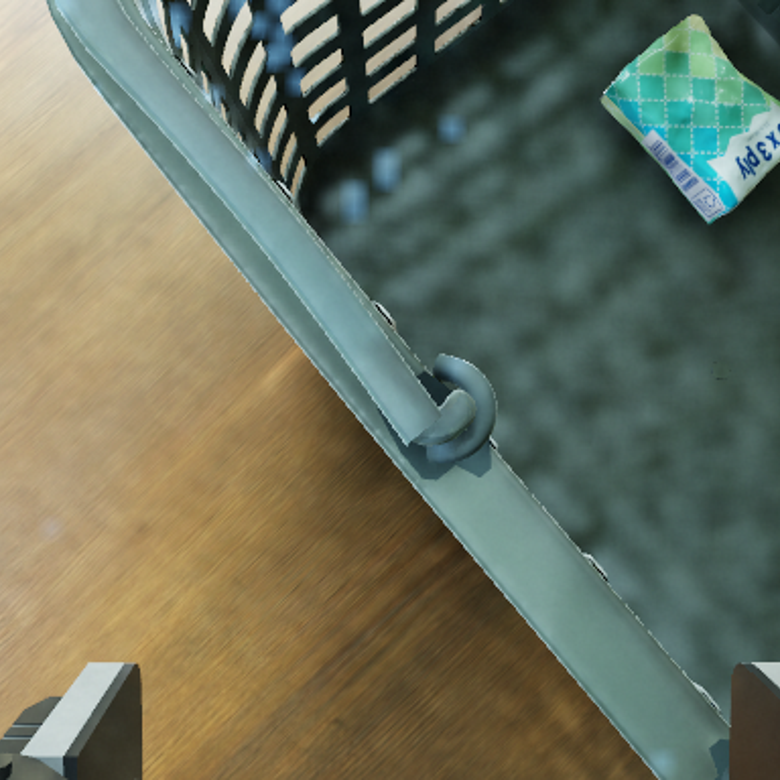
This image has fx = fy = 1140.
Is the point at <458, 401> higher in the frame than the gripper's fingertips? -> yes
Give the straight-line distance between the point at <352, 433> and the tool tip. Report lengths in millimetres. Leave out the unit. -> 335
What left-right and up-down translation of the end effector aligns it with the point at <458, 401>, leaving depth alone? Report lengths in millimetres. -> 8 right, 42 up
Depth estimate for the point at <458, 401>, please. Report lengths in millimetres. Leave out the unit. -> 227
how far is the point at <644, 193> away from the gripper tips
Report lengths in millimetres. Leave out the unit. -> 366
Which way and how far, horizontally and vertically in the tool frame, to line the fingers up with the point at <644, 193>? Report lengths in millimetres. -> 112 right, 109 up
